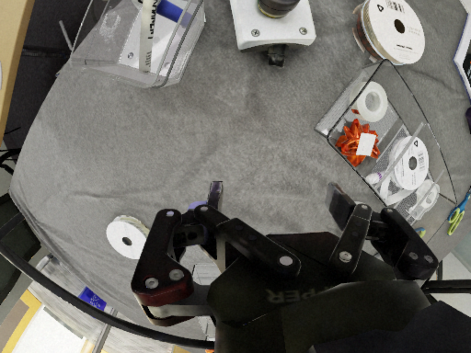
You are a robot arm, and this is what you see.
<question>How far the fingers are from the red gift bow near [364, 145]? Answer in millimetres.</question>
<answer>148</answer>
<question>To get the tool pointing straight at the white ribbon spool near [392, 42], which way do I go and by how much? Answer in millimetres. Use signs: + is right and down.</question>
<answer>(152, -161)</answer>
<question>I want to touch point [343, 86]. How should I move, in my own frame? Answer in millimetres. Positive means right and down and forward.</question>
<answer>(104, -96, 96)</answer>
<question>Must the end effector translate rightward to align with point [225, 162]? Reply YES or NO.</question>
<answer>NO</answer>
<question>Point [266, 78] within 200 mm of the fingers' ends? Reply YES or NO.</question>
<answer>YES</answer>
<question>Given the gripper's current pointing direction, how far ahead of the fingertips is the white ribbon spool near [392, 42]? Answer in millimetres.</question>
<answer>52</answer>
<question>the depth at point [225, 162]? Answer in millimetres.</question>
<answer>264</answer>
